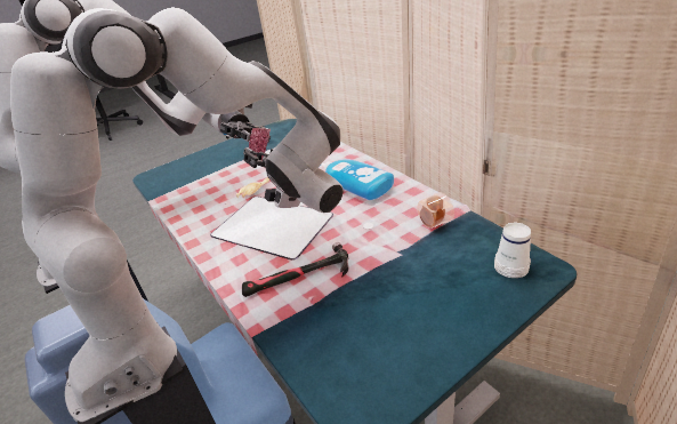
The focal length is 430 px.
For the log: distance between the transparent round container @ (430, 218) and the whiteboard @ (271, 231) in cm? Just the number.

45.5

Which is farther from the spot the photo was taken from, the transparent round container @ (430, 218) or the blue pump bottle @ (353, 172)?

blue pump bottle

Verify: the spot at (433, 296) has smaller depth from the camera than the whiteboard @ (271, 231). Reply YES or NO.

YES

